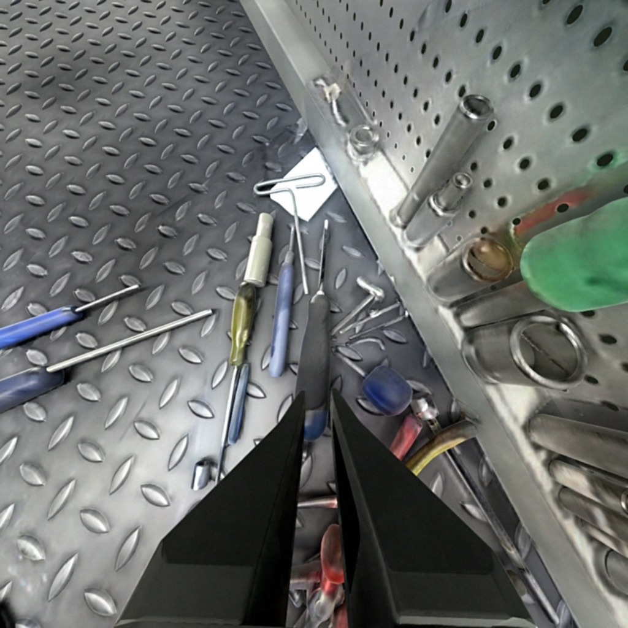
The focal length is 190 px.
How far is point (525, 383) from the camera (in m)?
0.106
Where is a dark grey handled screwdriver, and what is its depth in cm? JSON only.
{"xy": [321, 306], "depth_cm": 16.4}
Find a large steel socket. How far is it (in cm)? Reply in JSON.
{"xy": [496, 361], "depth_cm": 11.3}
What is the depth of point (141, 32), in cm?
30.4
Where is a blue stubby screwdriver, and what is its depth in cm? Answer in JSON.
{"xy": [386, 383], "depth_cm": 13.9}
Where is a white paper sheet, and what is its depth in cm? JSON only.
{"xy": [305, 205], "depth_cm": 21.4}
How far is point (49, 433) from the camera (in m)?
0.159
